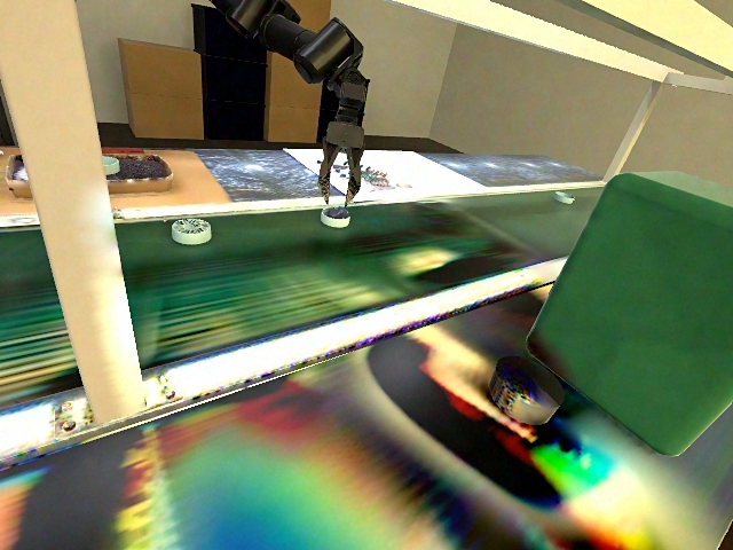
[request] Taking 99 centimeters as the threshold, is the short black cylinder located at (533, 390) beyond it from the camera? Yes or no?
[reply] no
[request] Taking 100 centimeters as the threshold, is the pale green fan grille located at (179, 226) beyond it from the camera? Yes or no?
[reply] no
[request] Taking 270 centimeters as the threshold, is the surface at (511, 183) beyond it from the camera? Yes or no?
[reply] no
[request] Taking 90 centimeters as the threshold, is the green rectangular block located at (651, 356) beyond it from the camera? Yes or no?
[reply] no
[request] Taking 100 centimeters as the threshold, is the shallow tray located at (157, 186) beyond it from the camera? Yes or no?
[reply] no
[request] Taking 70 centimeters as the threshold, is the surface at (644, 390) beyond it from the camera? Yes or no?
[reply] no
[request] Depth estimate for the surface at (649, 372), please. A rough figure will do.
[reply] approx. 42 centimeters
